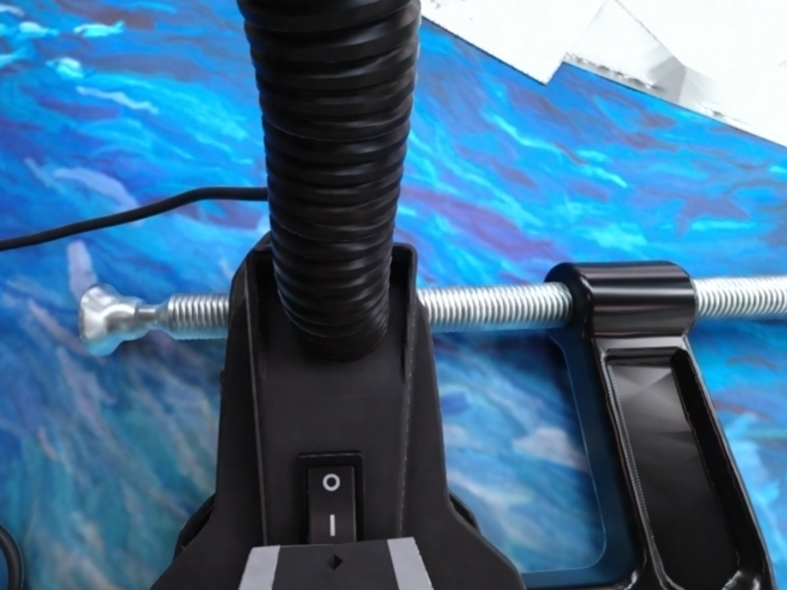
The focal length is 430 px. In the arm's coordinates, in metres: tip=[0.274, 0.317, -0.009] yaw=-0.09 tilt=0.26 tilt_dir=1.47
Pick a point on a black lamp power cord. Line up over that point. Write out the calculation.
Black lamp power cord: pixel (246, 194)
Where the gripper would land: (334, 557)
Error right in the picture ≈ -0.019 m
Error up in the picture ≈ 0.084 m
Picture right, in the arm's axes = (cos(yaw), sin(yaw)) = (cos(-0.09), sin(-0.09)) = (0.996, -0.090)
Picture up, in the arm's axes = (-sin(yaw), cos(yaw)) = (0.090, 0.996)
Move = error right · picture right + error up · picture up = -0.019 · (0.996, -0.090) + 0.084 · (0.090, 0.996) = (-0.011, 0.085) m
Goal = tip + move = (0.274, 0.317) + (-0.011, 0.085) = (0.263, 0.402) m
Distance to move = √((-0.011)² + 0.085²) = 0.086 m
Lined up before moving (within 0.02 m)? 0.086 ≥ 0.02, so no
